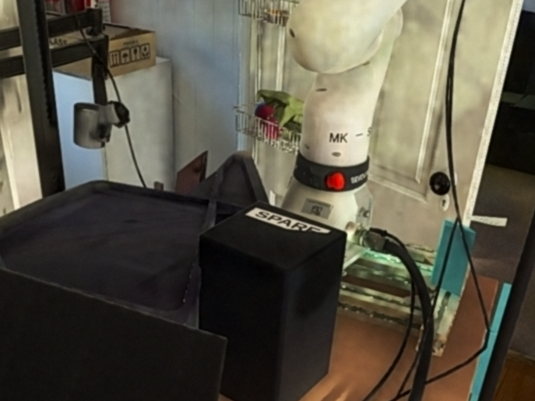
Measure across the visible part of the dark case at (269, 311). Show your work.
Real span ~ 17.2 cm
Edges: (198, 302), (335, 321)
Span in the image = sqrt((335 - 198)**2 + (321 - 302)**2) = 138 px
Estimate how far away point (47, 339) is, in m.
0.41
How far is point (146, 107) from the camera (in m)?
2.33
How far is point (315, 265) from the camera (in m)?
0.71
